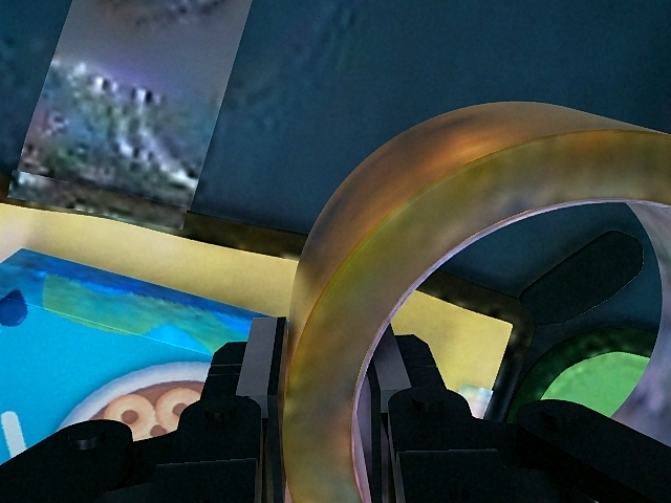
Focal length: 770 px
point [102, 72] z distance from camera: 234 mm.
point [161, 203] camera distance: 242 mm.
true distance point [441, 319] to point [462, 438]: 152 mm.
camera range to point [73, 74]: 233 mm.
